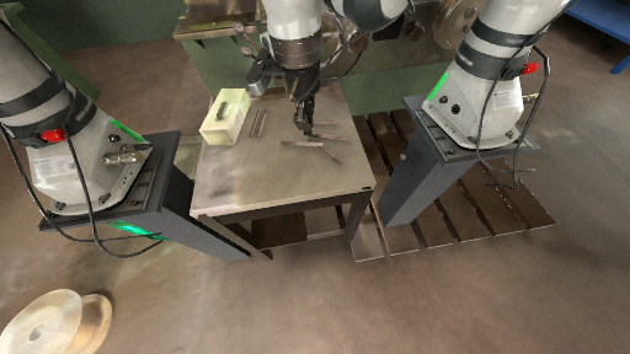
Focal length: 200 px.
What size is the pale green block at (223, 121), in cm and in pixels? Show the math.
Actual size ≈ 20.5 cm
Edges: (212, 144), (241, 88)
Size in pixels = sqrt((241 - 212)^2 + (144 - 88)^2) = 63 px
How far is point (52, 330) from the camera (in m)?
0.823
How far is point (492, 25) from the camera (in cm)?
34.8
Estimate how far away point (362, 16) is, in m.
0.259
